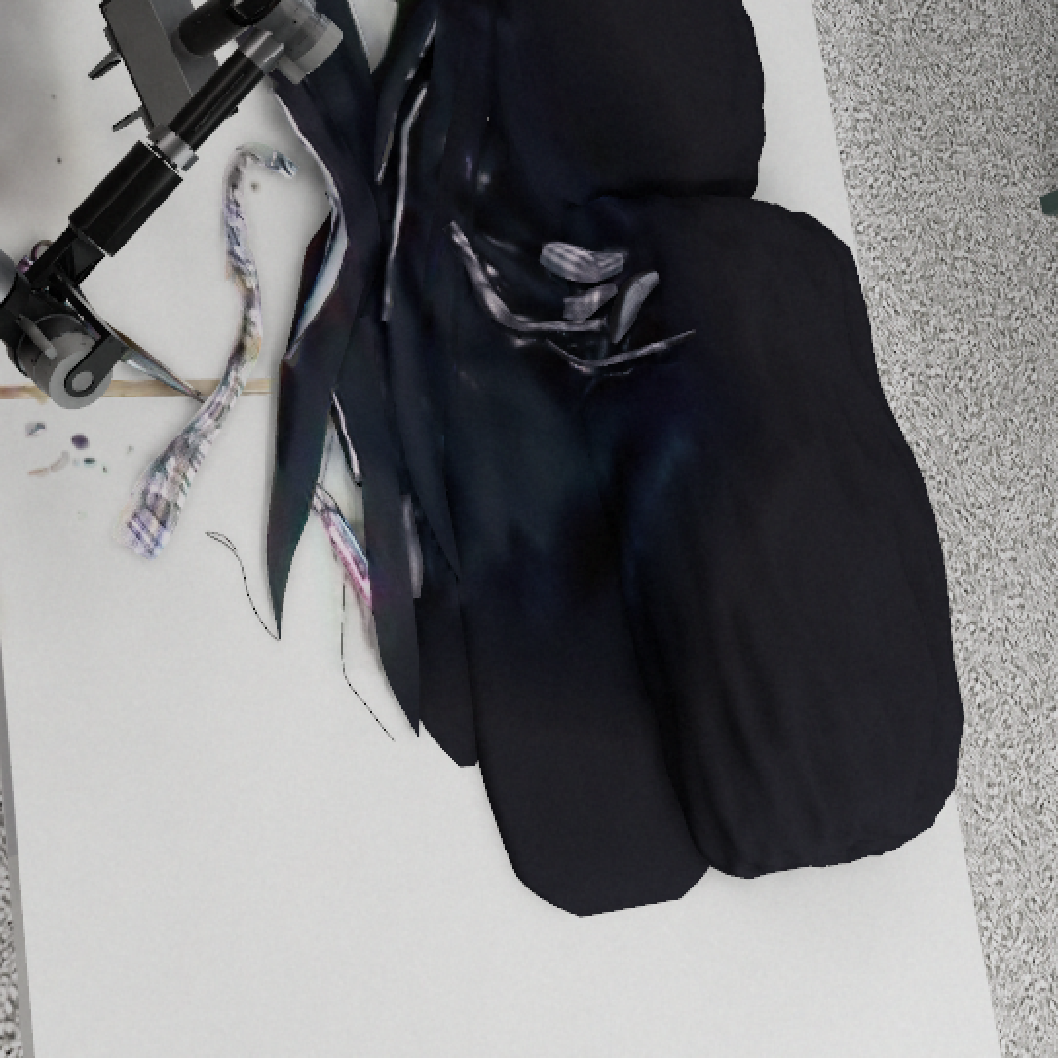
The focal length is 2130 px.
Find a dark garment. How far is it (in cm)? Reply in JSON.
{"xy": [581, 747], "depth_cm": 229.6}
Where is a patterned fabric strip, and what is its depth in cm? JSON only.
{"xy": [162, 482], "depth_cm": 208.8}
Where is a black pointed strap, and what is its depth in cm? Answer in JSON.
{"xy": [297, 464], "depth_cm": 218.2}
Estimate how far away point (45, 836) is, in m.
1.933
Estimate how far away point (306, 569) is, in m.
2.167
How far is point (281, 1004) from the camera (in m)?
2.025
